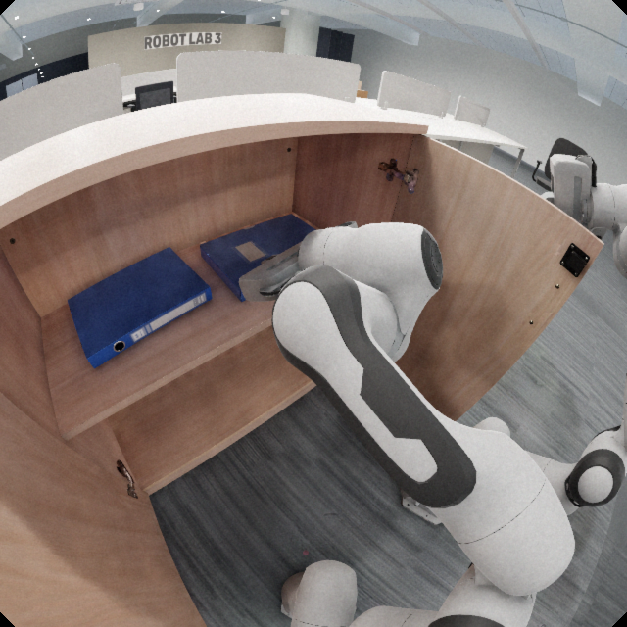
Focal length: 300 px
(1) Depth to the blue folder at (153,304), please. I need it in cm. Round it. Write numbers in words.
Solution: fifty-nine centimetres
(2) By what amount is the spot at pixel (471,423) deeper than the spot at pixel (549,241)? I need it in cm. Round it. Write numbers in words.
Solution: sixty-two centimetres
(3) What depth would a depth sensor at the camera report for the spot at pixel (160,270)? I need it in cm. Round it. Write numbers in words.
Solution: sixty-six centimetres
